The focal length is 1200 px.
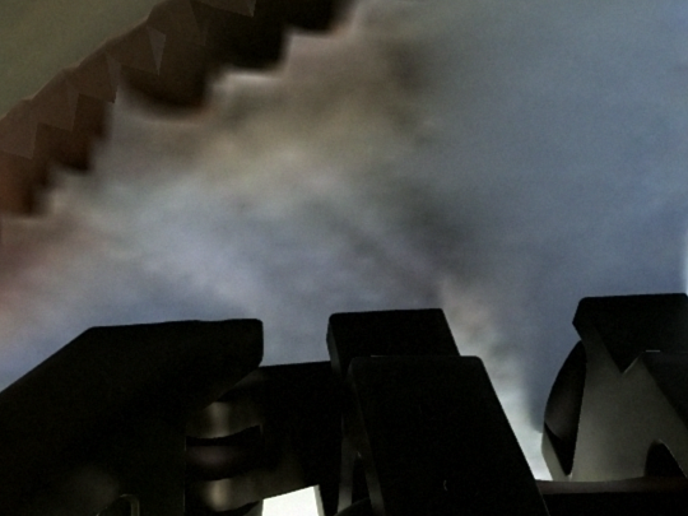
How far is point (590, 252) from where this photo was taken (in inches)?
4.67

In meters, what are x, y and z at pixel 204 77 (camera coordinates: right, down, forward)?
(-0.011, -0.014, 0.094)

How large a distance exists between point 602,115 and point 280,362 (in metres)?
0.042

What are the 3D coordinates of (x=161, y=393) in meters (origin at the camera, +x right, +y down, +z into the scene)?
(-0.016, 0.012, 0.105)

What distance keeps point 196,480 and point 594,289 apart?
0.045 m

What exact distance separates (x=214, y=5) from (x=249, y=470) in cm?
5.2

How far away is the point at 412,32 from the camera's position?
0.304 ft

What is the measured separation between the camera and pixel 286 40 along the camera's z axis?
9.2cm

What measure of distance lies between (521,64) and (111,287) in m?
0.042

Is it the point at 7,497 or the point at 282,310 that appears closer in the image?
the point at 7,497

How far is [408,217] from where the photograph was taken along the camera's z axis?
0.361 feet

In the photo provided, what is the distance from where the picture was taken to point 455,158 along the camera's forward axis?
10.5 centimetres

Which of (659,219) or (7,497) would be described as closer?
(7,497)

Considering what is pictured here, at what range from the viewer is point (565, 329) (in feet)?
0.420

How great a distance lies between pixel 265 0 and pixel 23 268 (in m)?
0.034

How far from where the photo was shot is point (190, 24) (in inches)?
3.67

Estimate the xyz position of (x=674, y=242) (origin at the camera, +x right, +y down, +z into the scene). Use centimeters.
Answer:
(3.2, -0.2, 12.0)

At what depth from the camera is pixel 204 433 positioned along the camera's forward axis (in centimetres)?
12.0

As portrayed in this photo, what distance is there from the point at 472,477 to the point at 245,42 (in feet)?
0.122

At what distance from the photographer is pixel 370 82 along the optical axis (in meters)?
0.096
